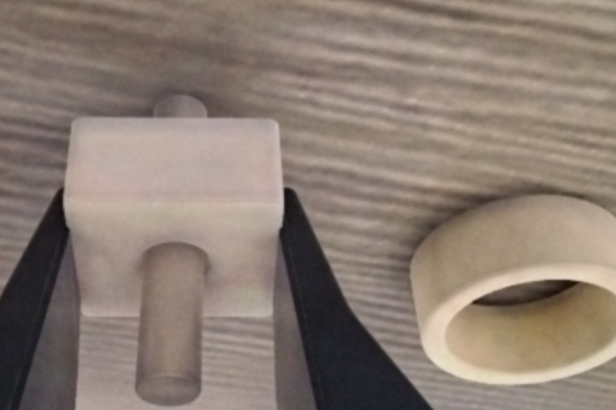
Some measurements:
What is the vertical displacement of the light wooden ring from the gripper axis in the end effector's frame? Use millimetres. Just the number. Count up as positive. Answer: -25
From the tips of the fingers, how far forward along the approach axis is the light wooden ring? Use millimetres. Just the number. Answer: 17
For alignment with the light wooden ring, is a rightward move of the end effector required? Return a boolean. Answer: True
